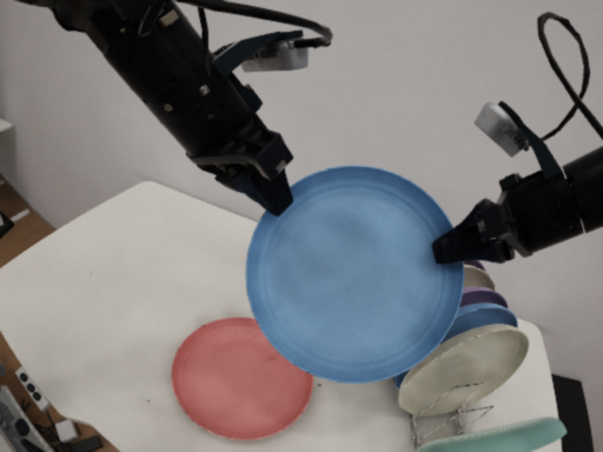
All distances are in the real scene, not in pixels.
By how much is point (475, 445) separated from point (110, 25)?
0.43 meters

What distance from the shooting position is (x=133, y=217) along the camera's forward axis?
0.65 m

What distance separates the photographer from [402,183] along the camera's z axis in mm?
270

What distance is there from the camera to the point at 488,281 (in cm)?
38.6

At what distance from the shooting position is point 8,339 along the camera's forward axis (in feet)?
0.94

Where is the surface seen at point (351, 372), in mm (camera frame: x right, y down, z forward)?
(44, 129, 230)

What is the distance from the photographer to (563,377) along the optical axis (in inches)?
22.24

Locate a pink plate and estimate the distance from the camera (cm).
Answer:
[229, 354], 40.5 cm

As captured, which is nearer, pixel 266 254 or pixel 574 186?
pixel 574 186

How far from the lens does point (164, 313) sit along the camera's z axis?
443mm

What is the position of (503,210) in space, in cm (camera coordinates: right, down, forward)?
(14.4, -1.1, 17.2)

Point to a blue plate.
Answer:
[379, 286]

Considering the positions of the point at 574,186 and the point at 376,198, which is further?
the point at 376,198

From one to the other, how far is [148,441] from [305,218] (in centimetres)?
35.0

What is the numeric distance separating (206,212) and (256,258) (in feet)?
1.65

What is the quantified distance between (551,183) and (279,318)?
25.6 cm

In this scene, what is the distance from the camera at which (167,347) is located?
0.39m

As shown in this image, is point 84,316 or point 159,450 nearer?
point 159,450

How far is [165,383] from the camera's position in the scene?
34.2 centimetres
